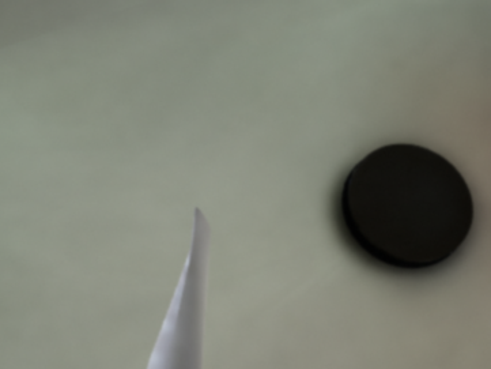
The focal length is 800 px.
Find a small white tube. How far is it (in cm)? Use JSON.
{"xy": [170, 360], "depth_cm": 8.5}
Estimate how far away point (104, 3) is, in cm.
42.0
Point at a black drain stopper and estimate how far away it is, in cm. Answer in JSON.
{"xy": [407, 225], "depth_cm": 40.8}
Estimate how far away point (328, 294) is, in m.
0.408
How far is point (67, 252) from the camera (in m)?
0.403
